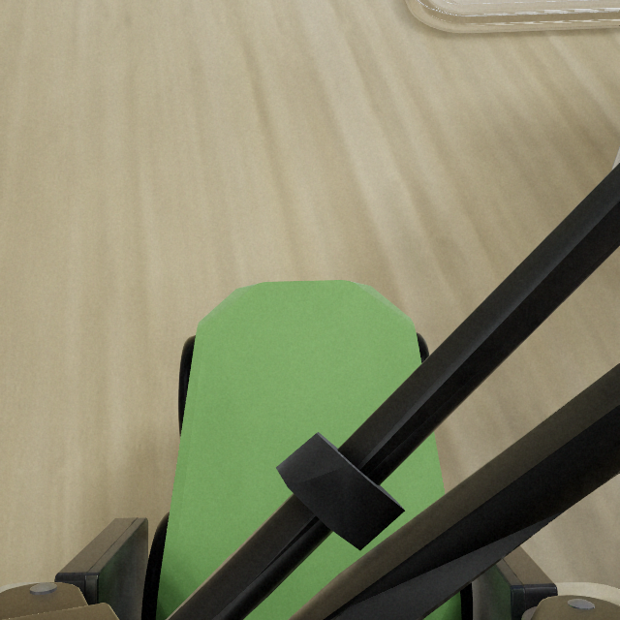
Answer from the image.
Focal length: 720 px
What's the camera depth reading for pixel column 240, row 139? Roughly is fine.
=> 31 centimeters
Is pixel column 196, row 342 in front of pixel column 211, row 156, as seen from the camera? (Y/N)
=> Y
distance from camera to pixel column 0, row 466? Roughly is fine.
=> 21 centimeters
How far off is pixel column 173, row 404 from whoever took this picture? Roughly is fine.
=> 22 centimeters
the camera and pixel column 271, row 284 less than 30 centimeters apart? (Y/N)
=> Y
What is the distance between the camera and pixel column 250, row 268? Roughly is fine.
=> 26 centimeters
What distance is there between pixel column 211, row 156 and pixel column 0, row 466? Roughly is fine.
=> 15 centimeters
